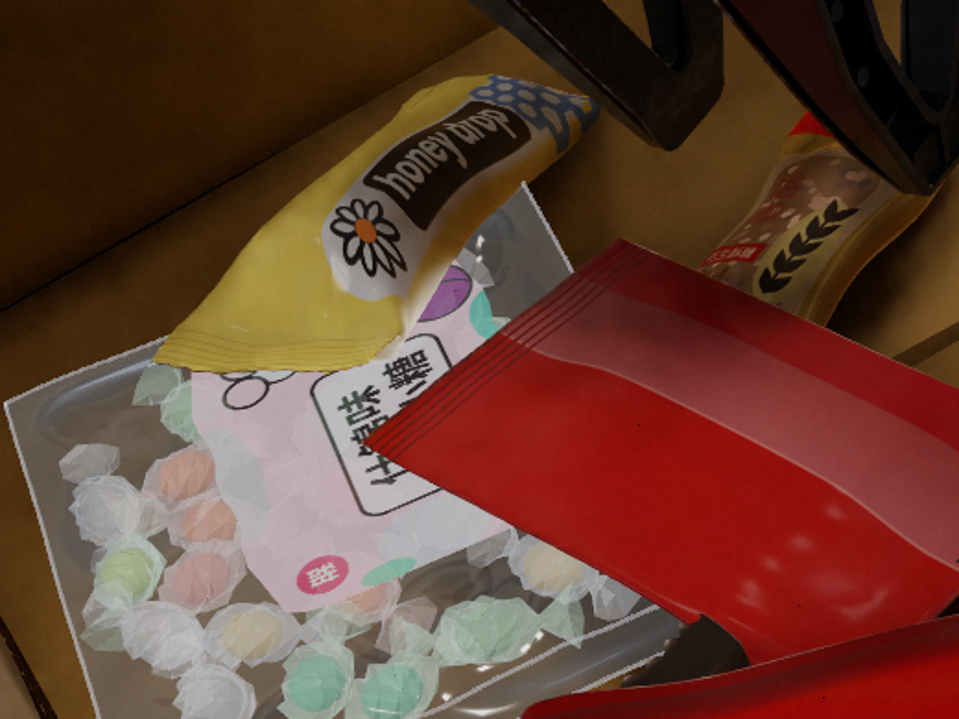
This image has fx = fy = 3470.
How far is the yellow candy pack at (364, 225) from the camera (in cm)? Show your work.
Physical span ≈ 2.4 cm
Edge pixels: (313, 181), (436, 287)
Span in the image = √((436 − 313)² + (287 − 181)²) = 162 px
Depth = focal length × physical span ÷ span in the image = 3470 × 2.4 ÷ 162 = 51.4 cm
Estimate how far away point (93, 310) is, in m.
0.57
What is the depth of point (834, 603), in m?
0.45
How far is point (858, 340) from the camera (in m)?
0.50
